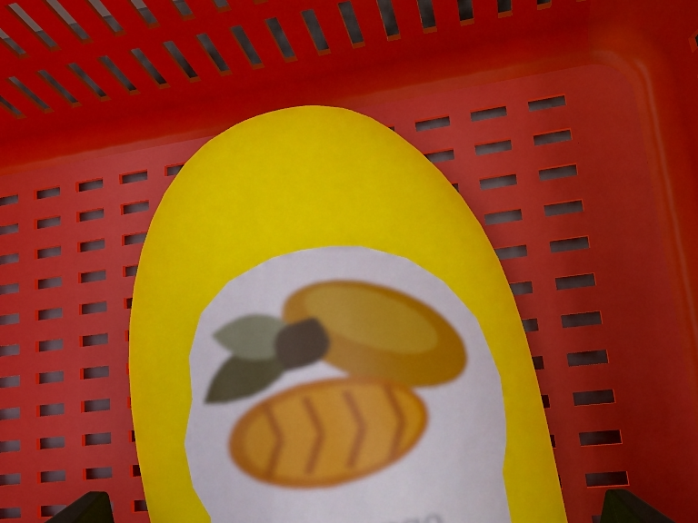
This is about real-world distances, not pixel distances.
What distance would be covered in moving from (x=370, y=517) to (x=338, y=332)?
22 mm

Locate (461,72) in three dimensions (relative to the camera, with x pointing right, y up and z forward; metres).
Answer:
(0.024, 0.040, 0.139)

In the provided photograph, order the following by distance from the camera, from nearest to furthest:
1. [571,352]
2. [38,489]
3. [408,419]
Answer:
[408,419]
[571,352]
[38,489]

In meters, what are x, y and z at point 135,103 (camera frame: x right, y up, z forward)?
(-0.049, 0.036, 0.149)

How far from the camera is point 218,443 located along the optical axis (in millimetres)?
80

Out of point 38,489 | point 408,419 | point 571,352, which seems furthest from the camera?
point 38,489

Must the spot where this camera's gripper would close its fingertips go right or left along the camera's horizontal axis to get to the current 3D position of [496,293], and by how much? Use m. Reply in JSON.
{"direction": "right", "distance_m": 0.020}

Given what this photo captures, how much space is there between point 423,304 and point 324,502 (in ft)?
0.09

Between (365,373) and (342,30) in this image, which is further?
(342,30)

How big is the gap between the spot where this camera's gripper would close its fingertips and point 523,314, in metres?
0.05

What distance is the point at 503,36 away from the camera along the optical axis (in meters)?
0.13

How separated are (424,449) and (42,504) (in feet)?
0.36

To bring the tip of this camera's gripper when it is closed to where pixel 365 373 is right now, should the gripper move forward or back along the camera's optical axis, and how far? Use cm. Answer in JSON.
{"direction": "back", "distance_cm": 2.5}

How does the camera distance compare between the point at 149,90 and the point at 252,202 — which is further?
the point at 149,90

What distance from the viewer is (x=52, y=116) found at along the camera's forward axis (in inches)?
5.98

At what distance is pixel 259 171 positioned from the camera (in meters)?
0.09

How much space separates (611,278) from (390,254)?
61 mm

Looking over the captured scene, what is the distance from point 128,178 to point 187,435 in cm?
9.5

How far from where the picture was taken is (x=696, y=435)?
11.9 centimetres

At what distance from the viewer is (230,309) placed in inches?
3.26

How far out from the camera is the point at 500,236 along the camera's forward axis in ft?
0.44

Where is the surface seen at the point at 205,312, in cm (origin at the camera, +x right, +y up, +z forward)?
(-1.8, -0.7, 8.4)

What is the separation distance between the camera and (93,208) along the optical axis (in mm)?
157

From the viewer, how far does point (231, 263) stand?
8.6 cm

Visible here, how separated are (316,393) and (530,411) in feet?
0.11

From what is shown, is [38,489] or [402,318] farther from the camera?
[38,489]

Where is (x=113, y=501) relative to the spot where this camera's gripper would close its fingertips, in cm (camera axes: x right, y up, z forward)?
(-5.4, -1.2, 4.0)
